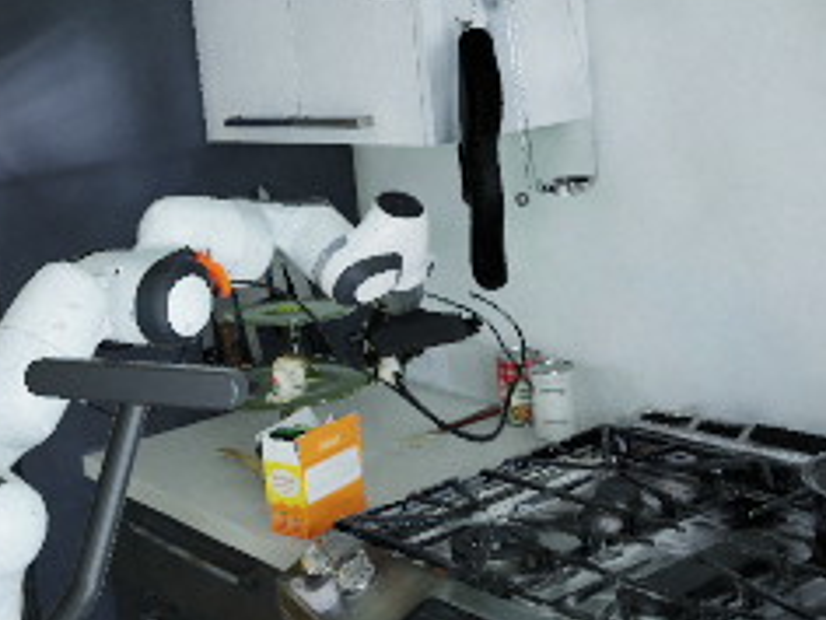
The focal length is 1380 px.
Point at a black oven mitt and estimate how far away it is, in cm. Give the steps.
Pixel: (481, 145)
Edges: (479, 28), (484, 290)
Size in the image = √((484 − 479)² + (290 − 28)²) = 262 px
Physical size ≈ 37.6 cm
Distance = focal length × physical size / size in the image = 1380 × 37.6 / 262 = 198.0 cm
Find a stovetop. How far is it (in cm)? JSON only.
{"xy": [544, 453], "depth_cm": 201.8}
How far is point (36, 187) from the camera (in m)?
2.313
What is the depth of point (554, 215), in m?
2.244
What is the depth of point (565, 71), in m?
2.106
